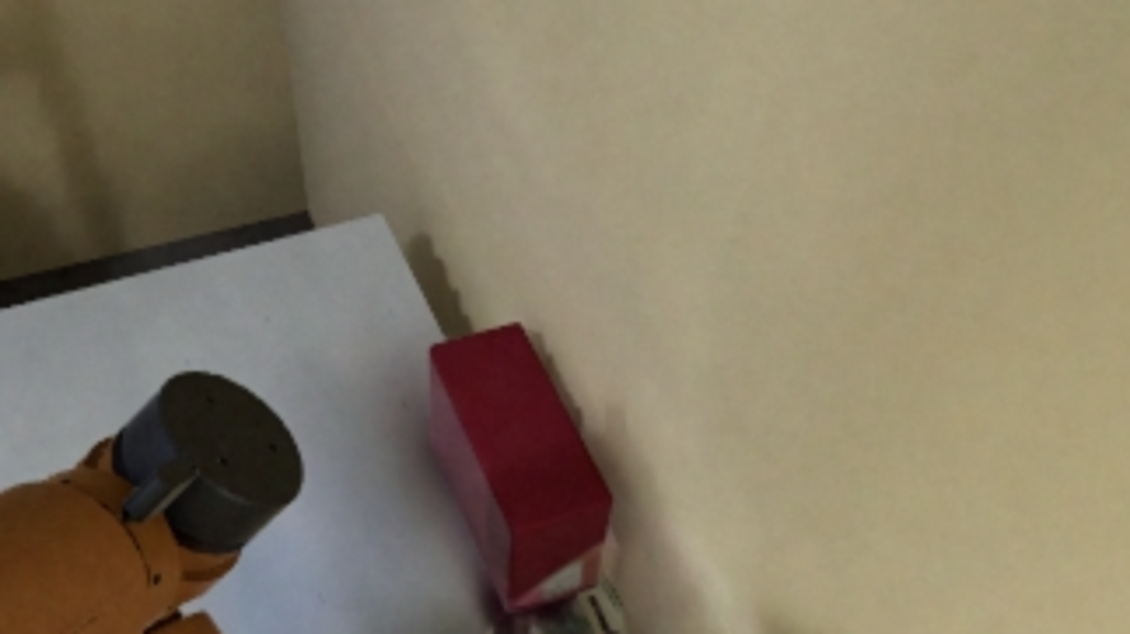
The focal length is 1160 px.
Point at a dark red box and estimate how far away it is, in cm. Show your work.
Pixel: (530, 499)
Opposite edges: (460, 336), (576, 592)
Apparent size = √((576 − 460)² + (592 − 336)²) = 281 px
Physical size ≈ 26.9 cm
Depth = focal length × physical size ÷ apparent size = 1160 × 26.9 ÷ 281 = 111.0 cm
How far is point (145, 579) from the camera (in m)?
0.592
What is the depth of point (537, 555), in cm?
104.2
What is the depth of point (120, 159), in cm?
217.3
